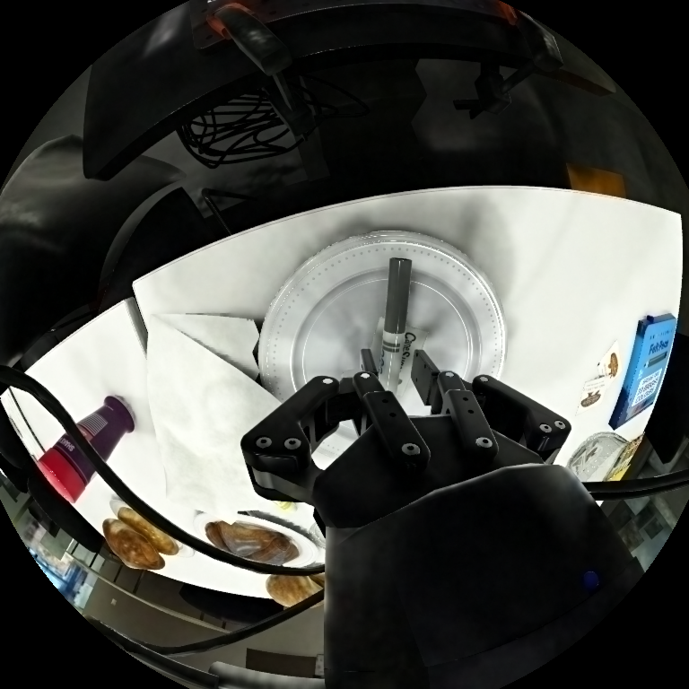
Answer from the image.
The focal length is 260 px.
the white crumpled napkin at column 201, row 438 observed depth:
196 mm.
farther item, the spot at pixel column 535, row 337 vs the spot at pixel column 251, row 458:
The spot at pixel column 535, row 337.
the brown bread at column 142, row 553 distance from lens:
229 mm.
